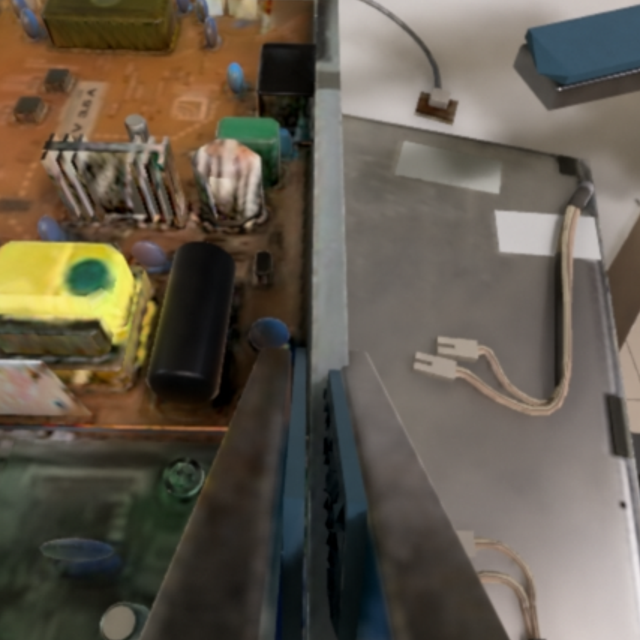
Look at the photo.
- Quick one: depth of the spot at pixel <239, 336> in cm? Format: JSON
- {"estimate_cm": 11.8}
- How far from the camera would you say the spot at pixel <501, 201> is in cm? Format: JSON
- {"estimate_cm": 19.6}
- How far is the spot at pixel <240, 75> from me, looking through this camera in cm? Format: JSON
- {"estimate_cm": 17.6}
